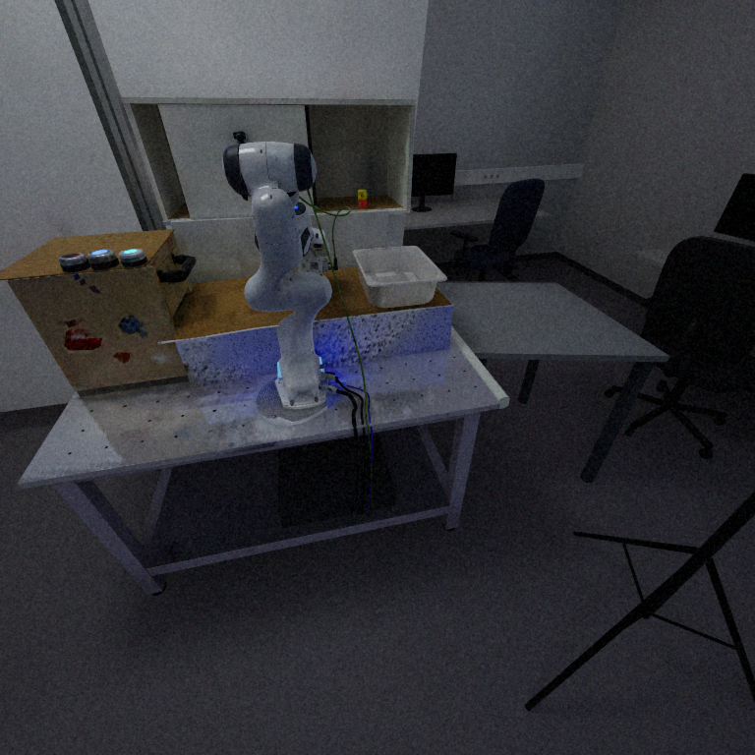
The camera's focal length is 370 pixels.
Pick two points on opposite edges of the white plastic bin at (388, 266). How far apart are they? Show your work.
Actual size ≈ 33.4 cm
Edge pixels: (359, 279), (443, 272)
Size in pixels = √((443 − 359)² + (279 − 272)²) = 84 px
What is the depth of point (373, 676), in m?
1.295
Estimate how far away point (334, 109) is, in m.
1.647
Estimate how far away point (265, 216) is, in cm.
87.2
